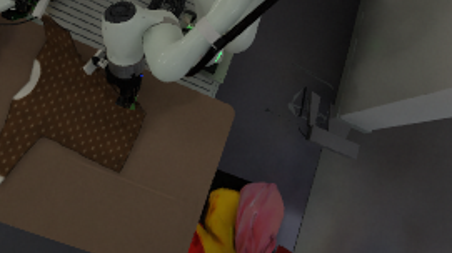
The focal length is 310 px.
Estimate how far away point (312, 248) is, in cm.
197.9
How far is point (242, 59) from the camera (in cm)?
215.3
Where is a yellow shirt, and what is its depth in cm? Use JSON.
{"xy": [219, 245], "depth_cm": 135.3}
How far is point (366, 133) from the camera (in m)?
2.246
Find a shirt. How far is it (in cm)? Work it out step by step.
Position in the image: (57, 70)
Edges: (15, 94), (134, 140)
Apparent span = sqrt((134 - 15)^2 + (140 - 94)^2) = 128 px
Real span ≈ 39.6 cm
Depth = focal length * real span / apparent span = 310 * 39.6 / 128 = 95.9 cm
